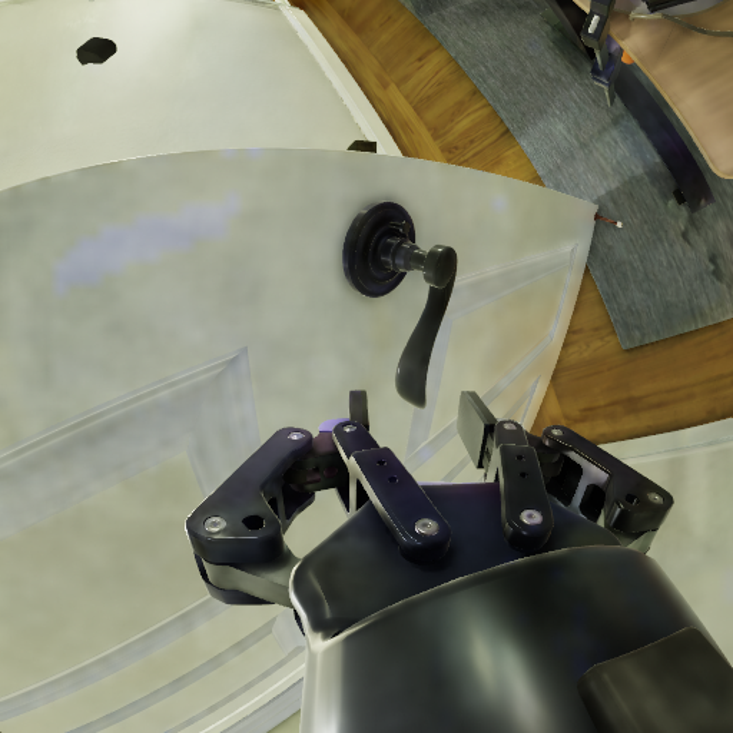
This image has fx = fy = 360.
[request] Between the spot at pixel (573,473) and the spot at pixel (228,55), which is further from where the shot was taken? Format: JSON
[reply] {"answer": "spot at pixel (228,55)"}
[request] Length of the straight line joining the spot at pixel (228,55) and the spot at pixel (677,622) in centimetres? A rough figure will do. Format: JSON
[reply] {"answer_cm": 140}
[request] Roughly how far is the spot at pixel (185,236) from the spot at pixel (573,473) in the actual scene in centimetres? A rough figure will do. Format: JSON
[reply] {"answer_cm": 18}
[request] What distance is the spot at pixel (413,341) from the camera at in centimetres? A rough figure will do. Format: JSON
[reply] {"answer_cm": 22}
[request] Give me the depth of the spot at pixel (85,324). Give it in centimetres. A rough figure will do. Format: JSON
[reply] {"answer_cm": 12}
[request] From the viewpoint of this shot, is the spot at pixel (30,302) under 6.2 cm away? Format: JSON
[reply] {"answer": false}
[request] Depth reading at the spot at pixel (185,236) in centimetres? A rough figure will do. Format: JSON
[reply] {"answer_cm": 13}
